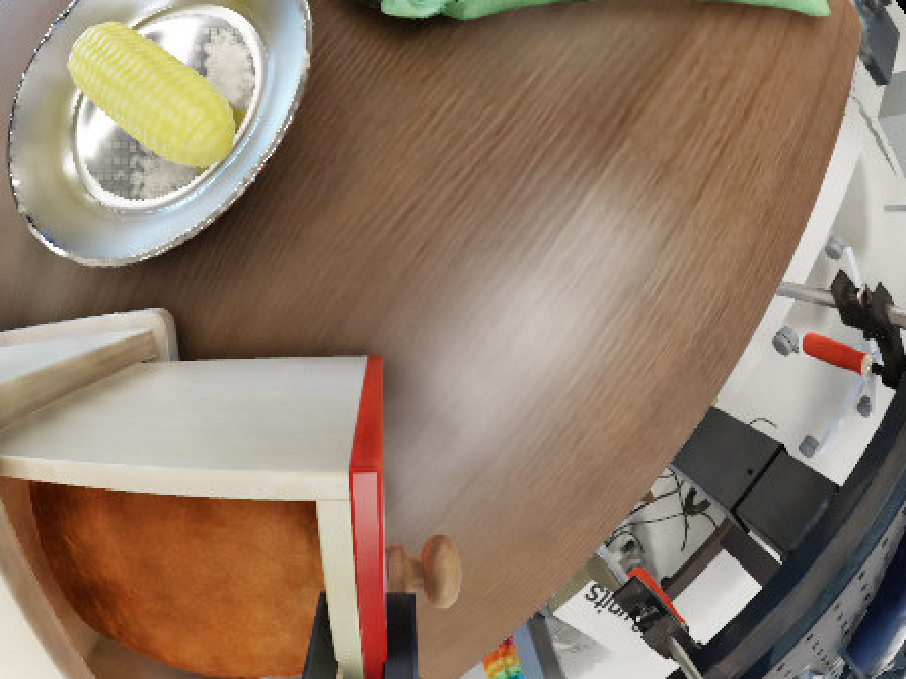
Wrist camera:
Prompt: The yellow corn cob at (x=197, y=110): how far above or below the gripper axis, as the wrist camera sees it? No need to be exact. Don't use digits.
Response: Up: fourteen centimetres

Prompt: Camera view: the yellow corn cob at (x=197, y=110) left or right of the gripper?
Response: Left

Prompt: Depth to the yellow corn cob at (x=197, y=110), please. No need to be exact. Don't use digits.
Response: Ten centimetres

